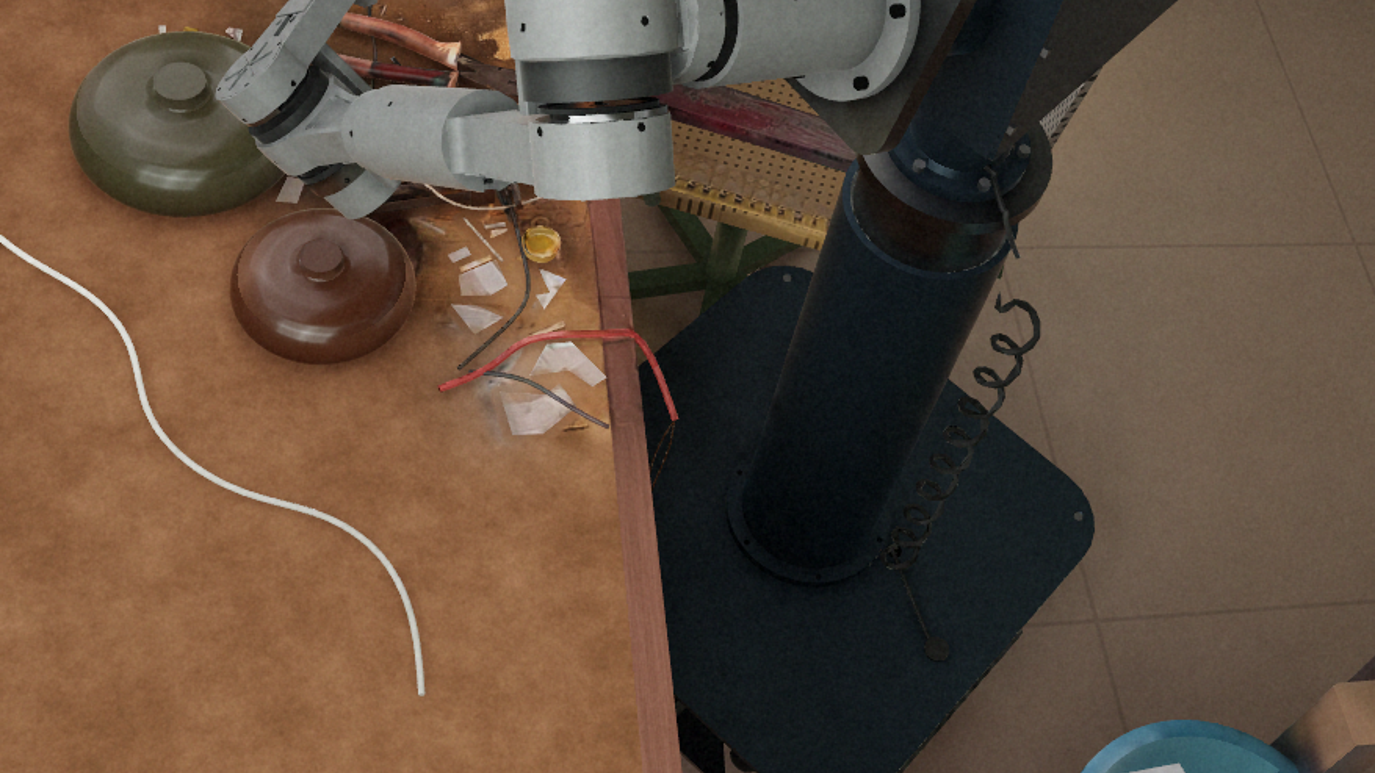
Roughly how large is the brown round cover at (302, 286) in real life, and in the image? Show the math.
True size ≈ 13.9 cm
Edges: (228, 286), (416, 286)
Size in pixels = 416 - 228 = 188 px
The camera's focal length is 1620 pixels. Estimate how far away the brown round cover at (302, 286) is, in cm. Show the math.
Distance from the camera = focal length × true size / size in pixels = 1620 × 13.9 / 188 = 119.8 cm
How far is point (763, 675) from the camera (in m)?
1.717
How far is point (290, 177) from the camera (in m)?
1.325
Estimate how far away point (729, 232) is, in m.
2.117
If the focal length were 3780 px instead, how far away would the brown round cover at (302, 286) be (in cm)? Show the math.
Distance from the camera = focal length × true size / size in pixels = 3780 × 13.9 / 188 = 279.5 cm
